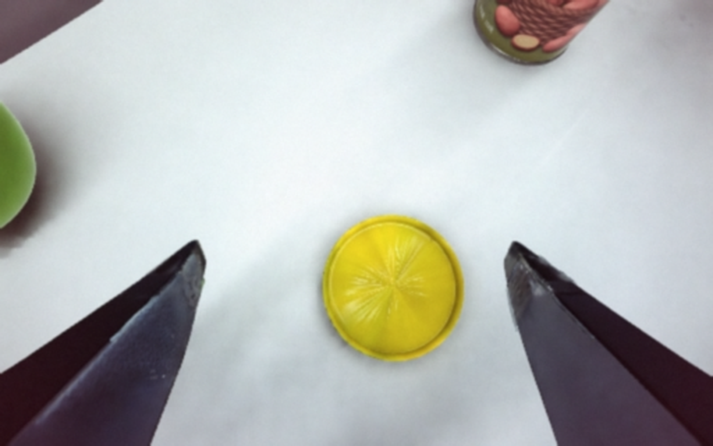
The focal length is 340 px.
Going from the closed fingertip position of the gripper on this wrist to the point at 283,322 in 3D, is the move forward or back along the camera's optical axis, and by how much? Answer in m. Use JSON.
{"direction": "forward", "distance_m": 0.066}

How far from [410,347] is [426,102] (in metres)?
0.141

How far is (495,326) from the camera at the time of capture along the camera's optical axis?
176 millimetres

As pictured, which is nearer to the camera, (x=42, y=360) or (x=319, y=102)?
(x=42, y=360)

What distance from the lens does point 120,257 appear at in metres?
0.165

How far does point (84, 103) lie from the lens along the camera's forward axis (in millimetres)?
182

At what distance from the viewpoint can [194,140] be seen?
18.3cm

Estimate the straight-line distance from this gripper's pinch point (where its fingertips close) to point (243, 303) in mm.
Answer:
92

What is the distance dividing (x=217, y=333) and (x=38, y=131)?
143 millimetres

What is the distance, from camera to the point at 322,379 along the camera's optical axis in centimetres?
16.1

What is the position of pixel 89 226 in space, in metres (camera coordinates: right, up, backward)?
(-0.133, -0.002, -0.167)

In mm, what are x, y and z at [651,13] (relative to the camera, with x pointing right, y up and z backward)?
(211, 150, -240)

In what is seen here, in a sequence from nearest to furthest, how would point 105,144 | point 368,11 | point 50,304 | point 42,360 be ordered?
1. point 42,360
2. point 50,304
3. point 105,144
4. point 368,11

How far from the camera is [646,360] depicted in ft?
0.198

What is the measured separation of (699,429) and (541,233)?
153 millimetres

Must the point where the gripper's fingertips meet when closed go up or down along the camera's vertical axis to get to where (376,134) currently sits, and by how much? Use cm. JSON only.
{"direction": "up", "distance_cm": 6.1}

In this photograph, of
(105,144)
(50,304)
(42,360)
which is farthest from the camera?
(105,144)

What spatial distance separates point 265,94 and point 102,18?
0.105 meters

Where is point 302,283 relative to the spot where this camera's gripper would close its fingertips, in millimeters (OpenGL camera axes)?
(-27, -21, -71)

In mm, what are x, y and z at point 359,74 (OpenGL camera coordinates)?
(2, 90, -203)

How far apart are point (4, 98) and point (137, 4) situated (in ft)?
0.287

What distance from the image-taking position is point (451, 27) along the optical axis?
21.9cm

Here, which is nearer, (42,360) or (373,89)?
(42,360)

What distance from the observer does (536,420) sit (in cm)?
16.7

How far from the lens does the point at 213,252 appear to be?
170mm

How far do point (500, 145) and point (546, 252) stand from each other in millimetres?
68

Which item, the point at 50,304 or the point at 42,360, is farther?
the point at 50,304
